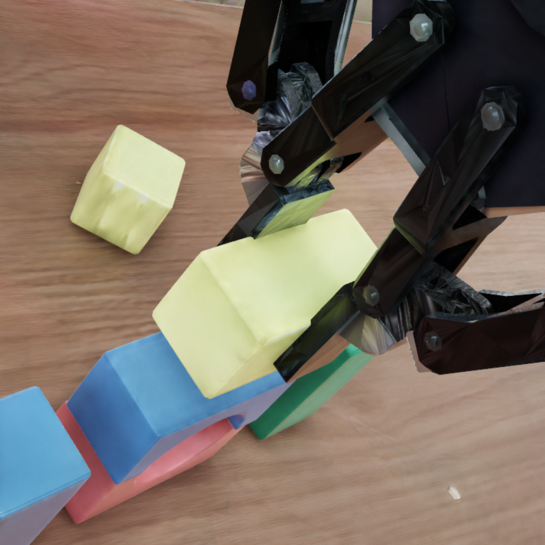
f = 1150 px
| which farther the small yellow block at pixel [127, 179] or point [366, 178] | Point [366, 178] |
| true distance point [265, 148] to point [366, 178] | 25.9 cm |
| the long yellow block at pixel [280, 290] distance from lens | 29.1 cm |
| point [260, 62] depth (from camera) | 27.9 cm |
